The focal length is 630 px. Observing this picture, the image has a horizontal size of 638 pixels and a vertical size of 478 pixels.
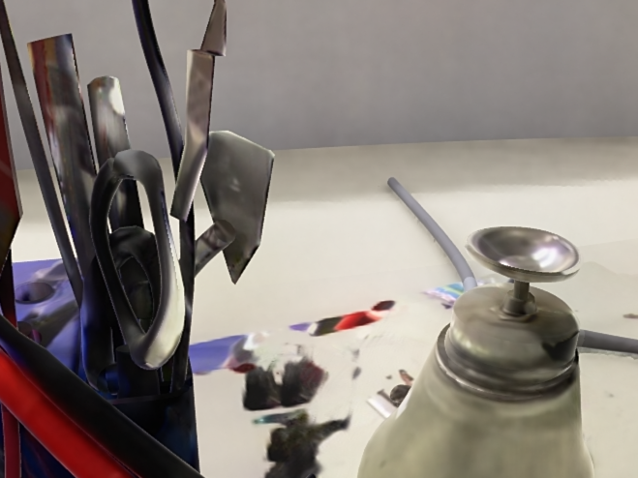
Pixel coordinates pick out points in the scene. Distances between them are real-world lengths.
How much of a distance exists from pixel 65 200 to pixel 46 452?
0.061 m

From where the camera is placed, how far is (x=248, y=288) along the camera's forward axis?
0.387 metres

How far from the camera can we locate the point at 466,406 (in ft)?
0.551

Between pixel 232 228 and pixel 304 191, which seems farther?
pixel 304 191

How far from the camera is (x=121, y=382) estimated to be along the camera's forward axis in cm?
13.6

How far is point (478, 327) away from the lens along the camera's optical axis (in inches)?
6.56

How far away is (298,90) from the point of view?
0.678 meters

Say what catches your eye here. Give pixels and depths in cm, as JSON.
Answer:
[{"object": "scissors", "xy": [164, 274], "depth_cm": 11.7}]

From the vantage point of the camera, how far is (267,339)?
333 mm

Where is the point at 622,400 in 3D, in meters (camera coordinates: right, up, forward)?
(0.150, -0.079, 0.281)

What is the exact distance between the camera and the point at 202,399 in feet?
0.926

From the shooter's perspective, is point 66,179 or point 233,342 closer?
point 66,179

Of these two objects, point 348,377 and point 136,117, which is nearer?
point 348,377

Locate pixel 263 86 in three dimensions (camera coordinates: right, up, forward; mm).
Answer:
(-59, 164, 665)

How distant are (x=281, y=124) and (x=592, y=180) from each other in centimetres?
34.2

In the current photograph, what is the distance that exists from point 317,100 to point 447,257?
0.316 m

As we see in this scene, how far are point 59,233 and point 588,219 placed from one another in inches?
18.79

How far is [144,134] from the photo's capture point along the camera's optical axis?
64.7 centimetres
